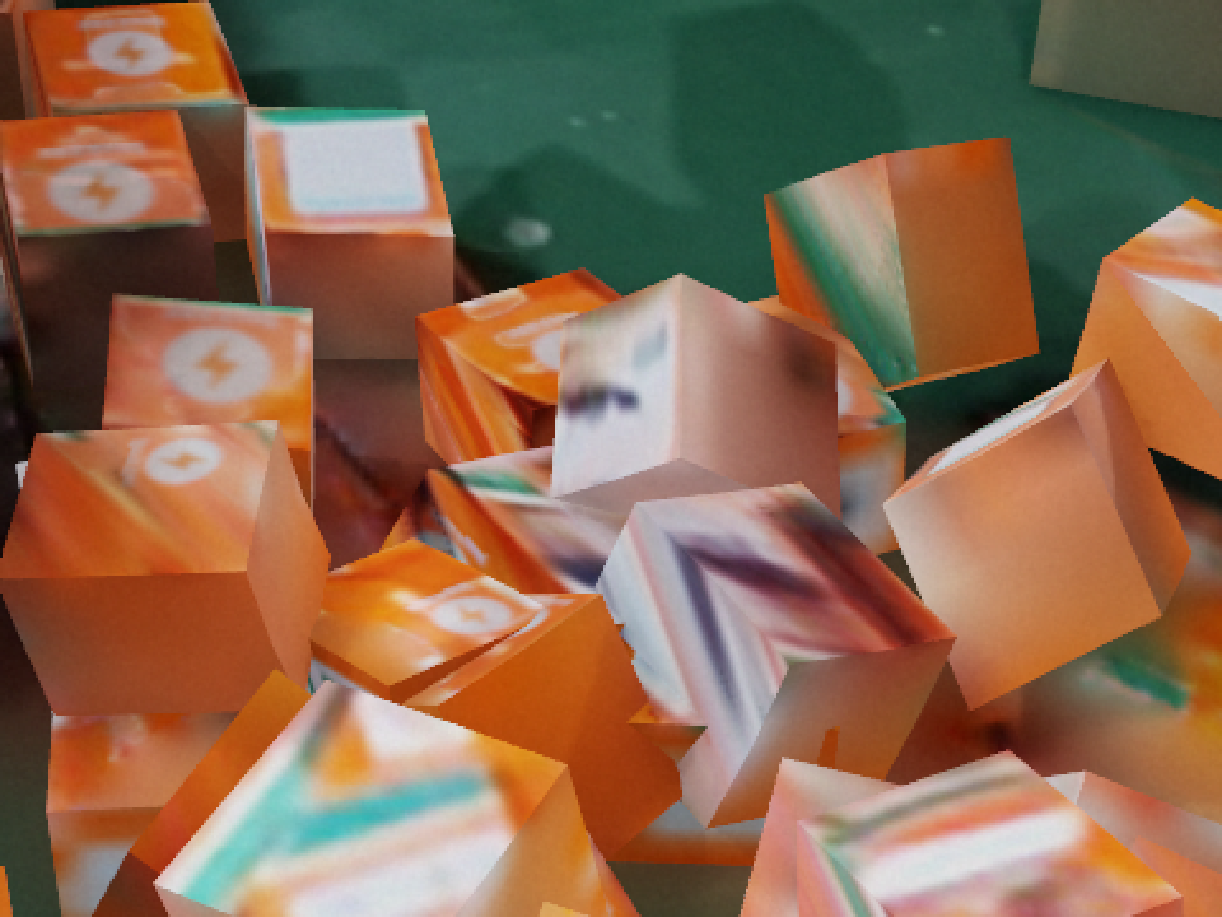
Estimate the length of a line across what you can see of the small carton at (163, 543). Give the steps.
True span ≈ 5.8 cm
Endpoints: (157, 428), (173, 712)
Span in pixels = √((173 - 157)² + (712 - 428)²) = 284 px
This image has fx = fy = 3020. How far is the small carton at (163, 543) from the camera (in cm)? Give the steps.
Depth = focal length × true span / span in pixels = 3020 × 5.8 / 284 = 61.7 cm
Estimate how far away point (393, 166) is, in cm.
73.1
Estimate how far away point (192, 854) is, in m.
0.506
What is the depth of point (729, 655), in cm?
59.7
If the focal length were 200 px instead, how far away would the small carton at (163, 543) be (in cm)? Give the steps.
Depth = focal length × true span / span in pixels = 200 × 5.8 / 284 = 4.1 cm
